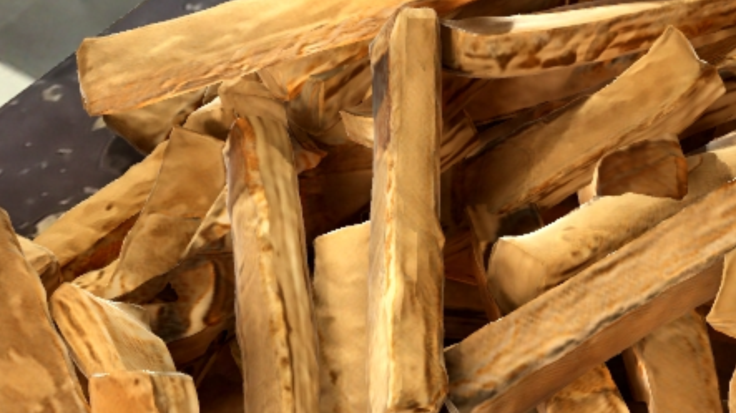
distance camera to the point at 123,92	1.55 m
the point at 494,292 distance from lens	1.49 m
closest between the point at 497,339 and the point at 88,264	The point at 497,339
